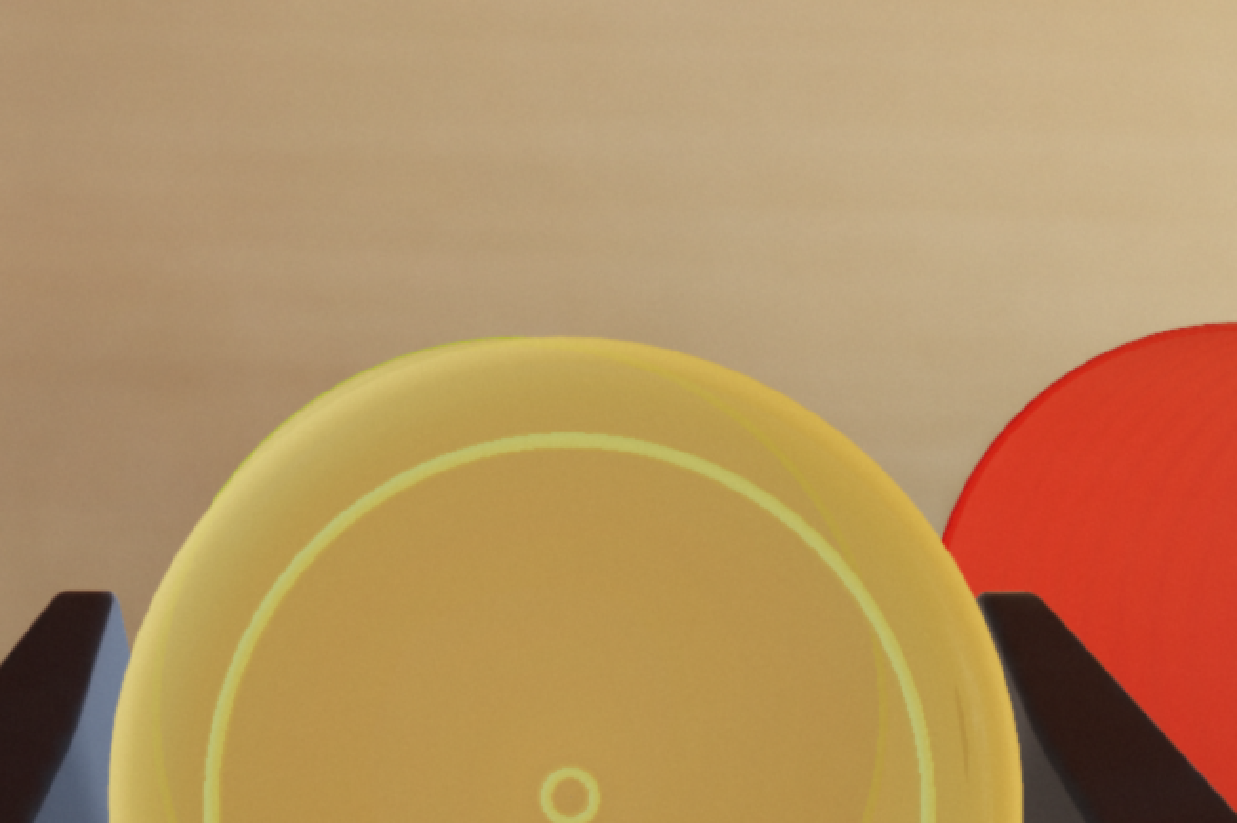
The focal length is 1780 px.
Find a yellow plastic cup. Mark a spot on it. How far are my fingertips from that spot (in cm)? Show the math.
Where the fingertips would meet: at (523, 636), depth ≈ 13.0 cm
Yellow plastic cup: at (839, 738), depth ≈ 10.3 cm
Ahead = object depth - fingertip depth = 10.3 - 13.0 = -2.7 cm
Right of the fingertips ≈ 1.7 cm
Down from the fingertips ≈ 0.2 cm
Total distance = √(ahead² + right² + down²) = √((-2.7)² + 1.7² + 0.2²) = 3.2 cm
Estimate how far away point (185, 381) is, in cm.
21.3
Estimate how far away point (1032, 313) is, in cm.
21.3
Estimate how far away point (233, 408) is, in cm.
21.3
